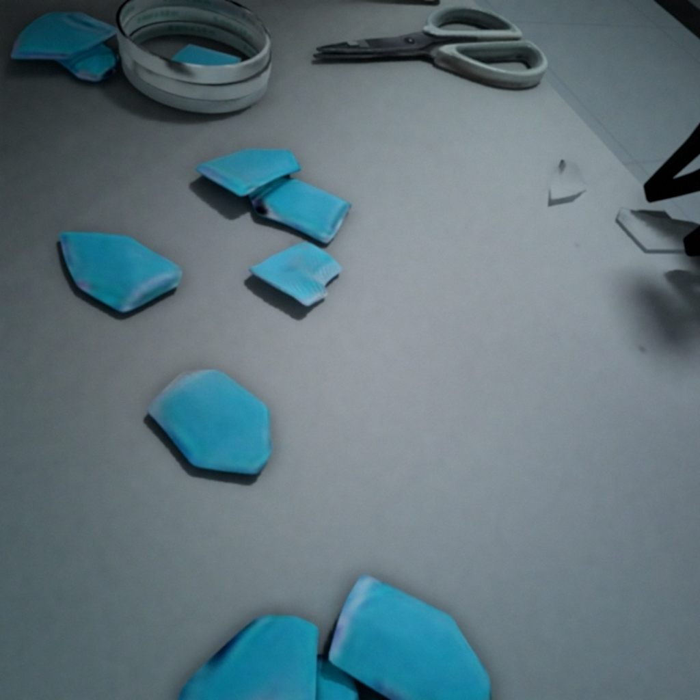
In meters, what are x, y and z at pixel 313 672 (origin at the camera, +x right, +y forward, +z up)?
(-0.011, 0.181, -0.093)

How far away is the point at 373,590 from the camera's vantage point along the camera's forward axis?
19.9 centimetres

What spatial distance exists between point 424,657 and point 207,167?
0.231 m

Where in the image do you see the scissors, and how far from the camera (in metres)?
[449, 52], 0.428 metres

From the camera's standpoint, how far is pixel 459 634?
203 millimetres

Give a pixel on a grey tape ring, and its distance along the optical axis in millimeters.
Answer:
(215,104), 340 millimeters

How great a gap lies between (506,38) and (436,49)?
66 millimetres

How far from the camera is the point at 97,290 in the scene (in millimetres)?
250

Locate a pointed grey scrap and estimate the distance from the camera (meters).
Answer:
[658,236], 0.369 meters

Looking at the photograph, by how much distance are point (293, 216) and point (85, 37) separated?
0.160 m

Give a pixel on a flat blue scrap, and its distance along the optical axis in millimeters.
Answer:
[396, 629], 193 millimeters

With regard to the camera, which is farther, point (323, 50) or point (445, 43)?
point (445, 43)

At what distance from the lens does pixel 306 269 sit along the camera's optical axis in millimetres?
282

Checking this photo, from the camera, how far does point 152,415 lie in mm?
224

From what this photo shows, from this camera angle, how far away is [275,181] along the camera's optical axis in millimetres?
313

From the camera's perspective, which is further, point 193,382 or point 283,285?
point 283,285

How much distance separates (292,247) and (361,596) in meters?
0.158

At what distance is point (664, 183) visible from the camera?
1.222 feet

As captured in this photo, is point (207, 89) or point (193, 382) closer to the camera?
point (193, 382)

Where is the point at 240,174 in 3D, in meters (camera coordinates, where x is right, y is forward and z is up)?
(-0.052, 0.300, 0.084)

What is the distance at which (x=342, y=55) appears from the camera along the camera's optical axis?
1.324 feet
